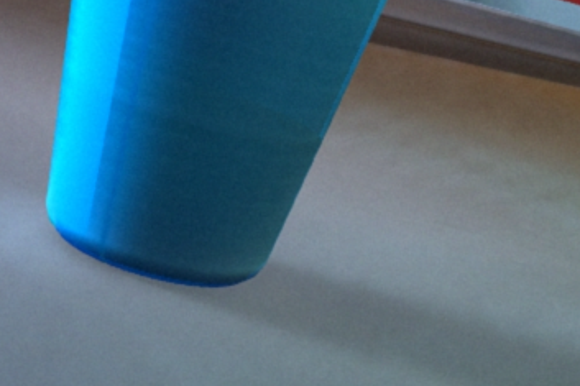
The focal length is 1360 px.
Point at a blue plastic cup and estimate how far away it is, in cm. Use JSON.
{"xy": [170, 124], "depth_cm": 29.3}
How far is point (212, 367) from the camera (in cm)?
26.8
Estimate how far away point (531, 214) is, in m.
0.547
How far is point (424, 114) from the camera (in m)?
0.761
